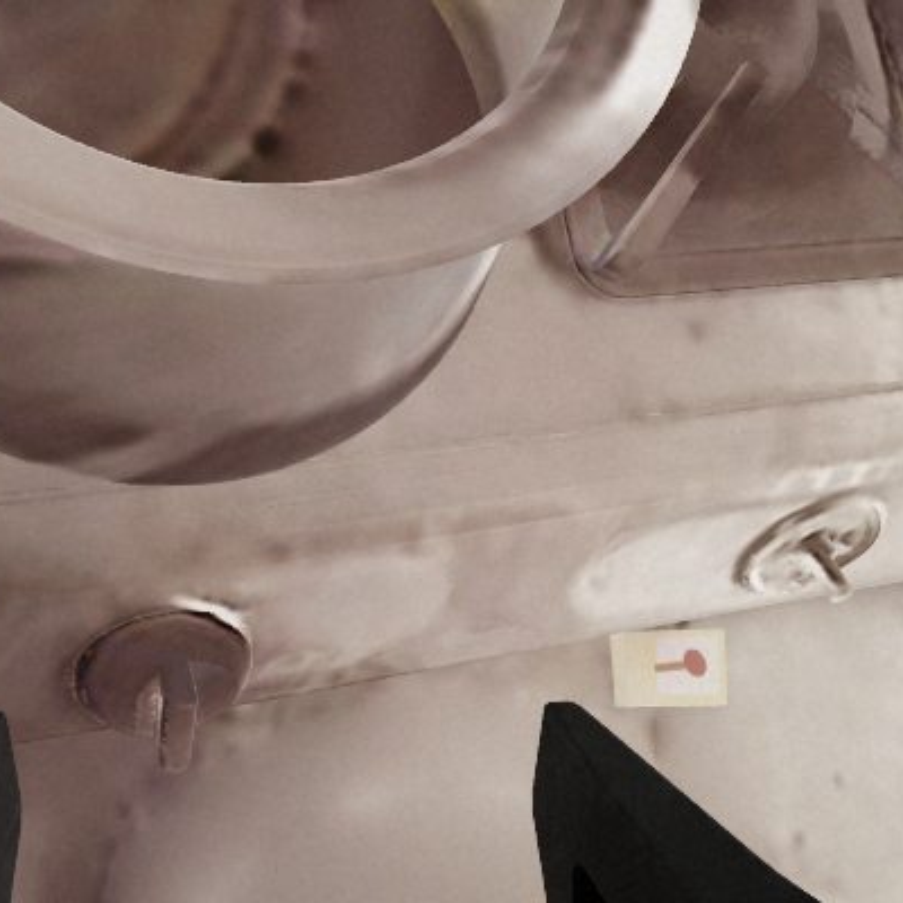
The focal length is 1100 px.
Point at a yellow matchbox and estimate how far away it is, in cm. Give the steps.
Pixel: (682, 664)
Endpoints: (612, 670), (726, 666)
Apparent size = √((726 − 612)² + (670 − 666)²) = 114 px
Actual size ≈ 4.9 cm
Depth = focal length × actual size / apparent size = 1100 × 4.9 / 114 = 47.3 cm
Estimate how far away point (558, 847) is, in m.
0.101
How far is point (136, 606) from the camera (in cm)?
30.0
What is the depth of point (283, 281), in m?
0.152
